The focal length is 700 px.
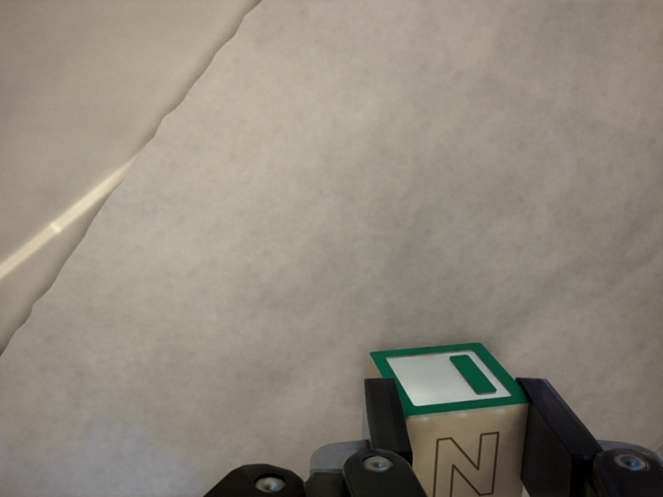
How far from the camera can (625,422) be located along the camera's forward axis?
216 mm

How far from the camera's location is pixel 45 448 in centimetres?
18.2

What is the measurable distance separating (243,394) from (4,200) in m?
0.078

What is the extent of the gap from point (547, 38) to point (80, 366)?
0.144m

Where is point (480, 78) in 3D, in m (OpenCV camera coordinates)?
(0.037, -0.042, 0.173)

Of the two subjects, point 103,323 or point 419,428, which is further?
point 103,323

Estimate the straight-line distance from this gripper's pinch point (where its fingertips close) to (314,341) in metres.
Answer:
0.043

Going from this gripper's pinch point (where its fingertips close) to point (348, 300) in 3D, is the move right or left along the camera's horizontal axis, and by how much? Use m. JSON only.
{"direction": "left", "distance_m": 0.023}

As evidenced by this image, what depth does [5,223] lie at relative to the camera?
166 mm

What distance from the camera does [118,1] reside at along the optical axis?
0.505ft

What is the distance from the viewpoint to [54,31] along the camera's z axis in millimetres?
154

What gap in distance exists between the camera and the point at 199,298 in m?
0.180

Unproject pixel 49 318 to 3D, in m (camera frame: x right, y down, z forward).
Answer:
(-0.069, 0.017, 0.172)

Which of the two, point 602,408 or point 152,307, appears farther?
point 602,408

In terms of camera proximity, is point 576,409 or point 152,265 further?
point 576,409

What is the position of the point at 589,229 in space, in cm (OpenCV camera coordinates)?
(7.1, -0.5, 19.4)

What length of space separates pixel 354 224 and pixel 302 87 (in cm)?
3.7

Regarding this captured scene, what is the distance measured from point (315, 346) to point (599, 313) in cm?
8.4

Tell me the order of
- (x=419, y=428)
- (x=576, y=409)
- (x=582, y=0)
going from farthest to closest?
(x=576, y=409) > (x=582, y=0) > (x=419, y=428)

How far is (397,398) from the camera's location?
0.490 feet

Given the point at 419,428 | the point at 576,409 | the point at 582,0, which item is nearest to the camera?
the point at 419,428

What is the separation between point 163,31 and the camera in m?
0.158

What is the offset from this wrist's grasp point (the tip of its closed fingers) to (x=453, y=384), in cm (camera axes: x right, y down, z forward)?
(0.0, -0.8, -0.5)

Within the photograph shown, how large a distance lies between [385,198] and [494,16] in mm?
51

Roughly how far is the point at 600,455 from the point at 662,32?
0.113m

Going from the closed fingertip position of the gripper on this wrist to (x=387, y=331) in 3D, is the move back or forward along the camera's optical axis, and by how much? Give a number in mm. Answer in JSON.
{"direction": "forward", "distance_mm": 27}

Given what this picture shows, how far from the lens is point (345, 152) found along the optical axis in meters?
0.173
